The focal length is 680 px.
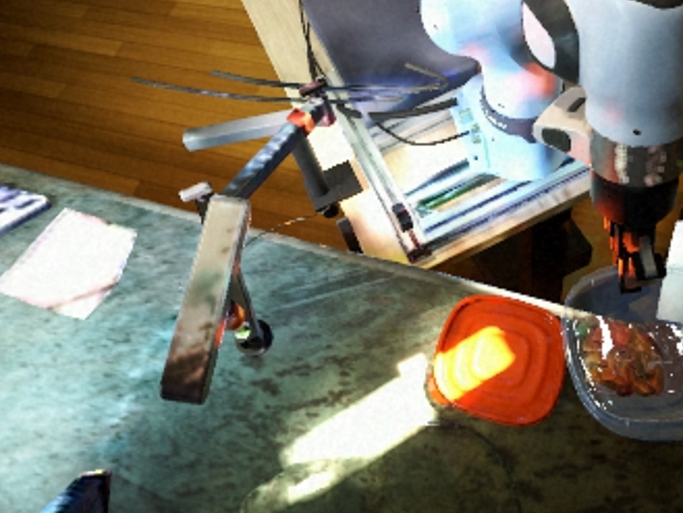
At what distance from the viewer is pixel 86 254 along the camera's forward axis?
109.2cm

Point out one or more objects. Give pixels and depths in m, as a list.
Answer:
- white napkin (59, 277): 1.084 m
- red lid (522, 358): 0.850 m

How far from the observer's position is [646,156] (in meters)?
0.516

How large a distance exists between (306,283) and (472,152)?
35.1 cm

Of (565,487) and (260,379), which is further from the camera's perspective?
(260,379)

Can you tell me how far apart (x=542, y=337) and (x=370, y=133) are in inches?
19.08

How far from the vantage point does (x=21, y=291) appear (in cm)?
108.7

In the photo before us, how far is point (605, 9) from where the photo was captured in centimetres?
45.0

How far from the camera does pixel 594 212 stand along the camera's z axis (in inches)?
75.37

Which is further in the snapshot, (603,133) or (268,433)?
(268,433)

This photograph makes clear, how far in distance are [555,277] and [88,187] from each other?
2.914 ft

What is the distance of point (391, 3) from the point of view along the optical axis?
1.260 m

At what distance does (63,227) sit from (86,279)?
0.118 meters

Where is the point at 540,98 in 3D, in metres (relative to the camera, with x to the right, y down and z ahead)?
(0.272, -0.215, 0.901)

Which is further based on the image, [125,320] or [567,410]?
[125,320]

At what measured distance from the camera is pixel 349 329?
0.928 m

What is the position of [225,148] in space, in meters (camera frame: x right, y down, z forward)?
(-0.400, -0.375, 2.358)

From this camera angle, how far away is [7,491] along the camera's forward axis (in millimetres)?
941
